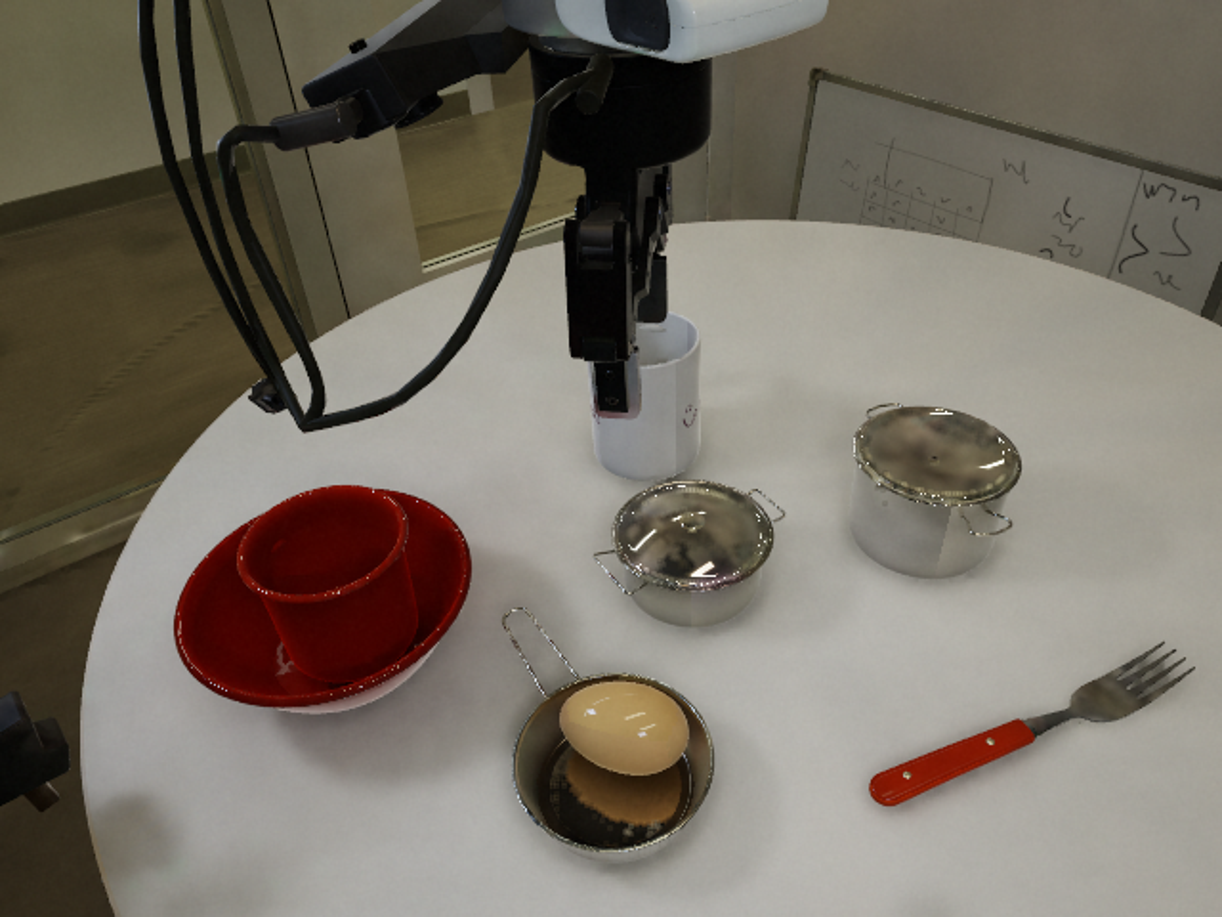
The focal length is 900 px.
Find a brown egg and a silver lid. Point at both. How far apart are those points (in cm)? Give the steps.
Brown egg: pixel (619, 709), depth ≈ 44.2 cm
Silver lid: pixel (715, 522), depth ≈ 54.0 cm
Difference across the image ≈ 10.3 cm
Depth difference = 54.0 - 44.2 = 9.8 cm
Distance = √(difference across the image² + depth difference²) = √(10.3² + 9.8²) = 14.2 cm
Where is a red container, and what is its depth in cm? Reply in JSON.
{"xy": [319, 572], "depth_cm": 55.3}
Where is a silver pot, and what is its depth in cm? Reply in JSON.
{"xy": [676, 612], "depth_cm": 53.0}
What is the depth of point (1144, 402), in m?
0.69
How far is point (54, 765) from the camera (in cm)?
43.6
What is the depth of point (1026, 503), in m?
0.61
